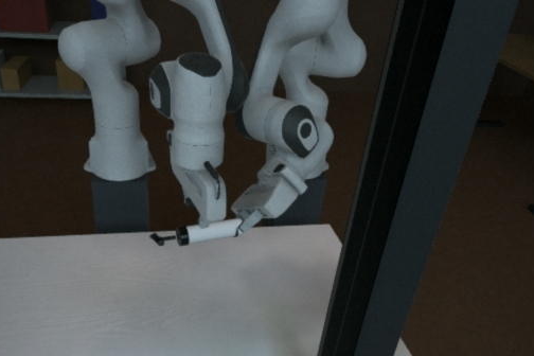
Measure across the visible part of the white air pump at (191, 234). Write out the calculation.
Actual size ≈ 16.8 cm
Endpoints: (153, 240), (238, 228)
Size in pixels = sqrt((238 - 153)^2 + (240 - 228)^2) = 86 px
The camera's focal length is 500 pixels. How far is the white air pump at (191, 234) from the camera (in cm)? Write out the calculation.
Distance = focal length * actual size / size in pixels = 500 * 16.8 / 86 = 97.7 cm
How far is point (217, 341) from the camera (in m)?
0.962
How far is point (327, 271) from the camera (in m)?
1.172
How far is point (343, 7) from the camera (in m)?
1.147
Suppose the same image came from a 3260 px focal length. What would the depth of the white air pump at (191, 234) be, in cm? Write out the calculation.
Distance = focal length * actual size / size in pixels = 3260 * 16.8 / 86 = 636.8 cm
